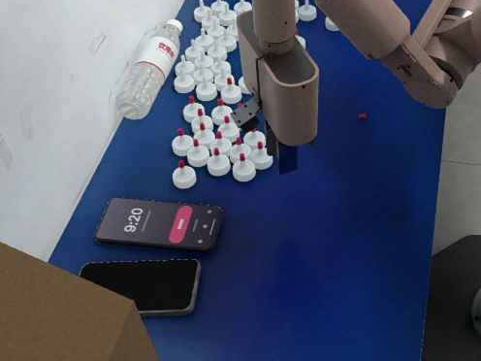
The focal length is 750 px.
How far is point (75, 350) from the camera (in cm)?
48.1
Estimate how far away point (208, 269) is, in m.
0.992
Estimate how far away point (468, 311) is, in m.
1.720
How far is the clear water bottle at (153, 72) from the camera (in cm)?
121.3
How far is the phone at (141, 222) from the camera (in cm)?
105.5
